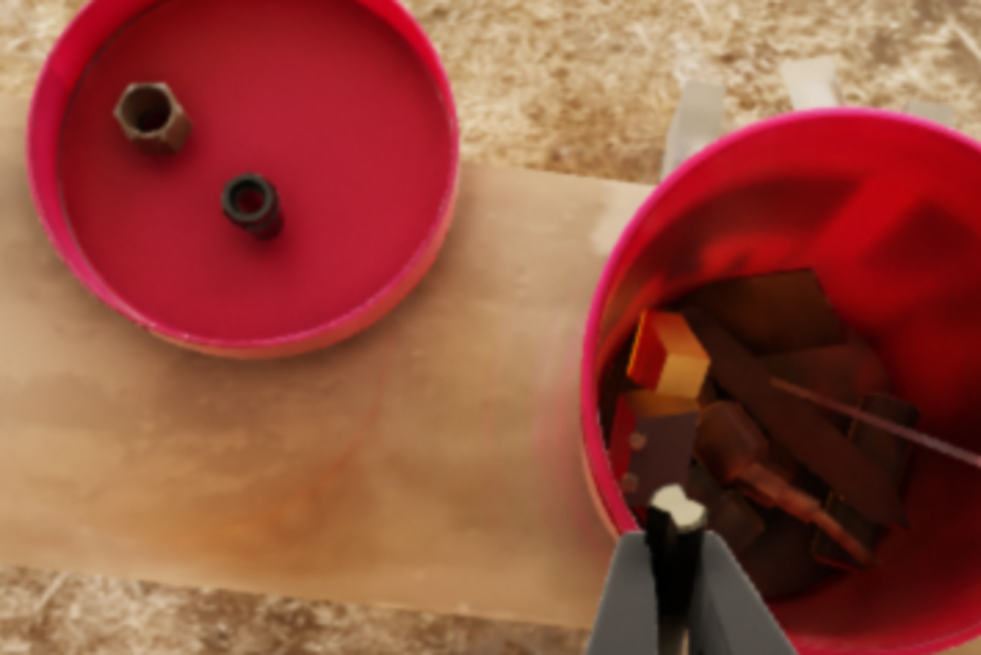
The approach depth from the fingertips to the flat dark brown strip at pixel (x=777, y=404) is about 12.9 cm.
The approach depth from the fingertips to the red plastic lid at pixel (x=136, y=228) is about 17.1 cm.
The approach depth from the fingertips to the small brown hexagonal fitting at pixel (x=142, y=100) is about 19.4 cm.
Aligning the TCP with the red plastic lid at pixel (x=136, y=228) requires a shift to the left.
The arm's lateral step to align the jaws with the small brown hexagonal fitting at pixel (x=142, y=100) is 13.8 cm to the left.
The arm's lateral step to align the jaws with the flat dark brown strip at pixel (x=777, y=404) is 4.4 cm to the right.
